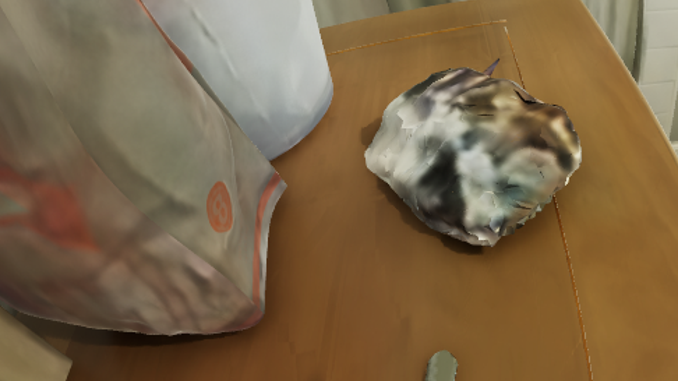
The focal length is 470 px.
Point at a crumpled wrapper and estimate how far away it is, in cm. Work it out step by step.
Location: (462, 151)
Endpoints: (411, 211), (528, 94)
Size in the image = sqrt((528 - 411)^2 + (211 - 94)^2) = 165 px
Physical size ≈ 9.3 cm
Distance from the camera = focal length * physical size / size in the image = 470 * 9.3 / 165 = 26.5 cm
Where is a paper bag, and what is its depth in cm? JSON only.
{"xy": [123, 205], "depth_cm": 17.5}
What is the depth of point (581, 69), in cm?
33.5
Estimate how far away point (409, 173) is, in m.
0.27
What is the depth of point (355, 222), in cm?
27.5
